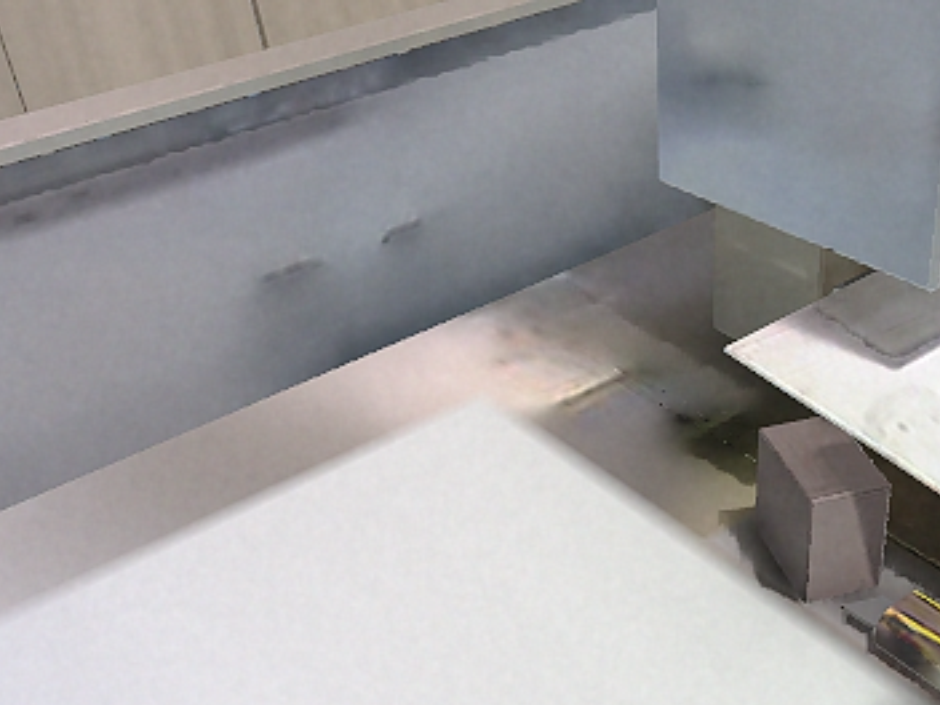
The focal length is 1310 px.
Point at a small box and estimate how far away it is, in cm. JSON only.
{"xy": [799, 484], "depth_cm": 50.6}
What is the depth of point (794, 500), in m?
0.513
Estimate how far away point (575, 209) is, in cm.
126.8
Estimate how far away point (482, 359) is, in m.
0.694
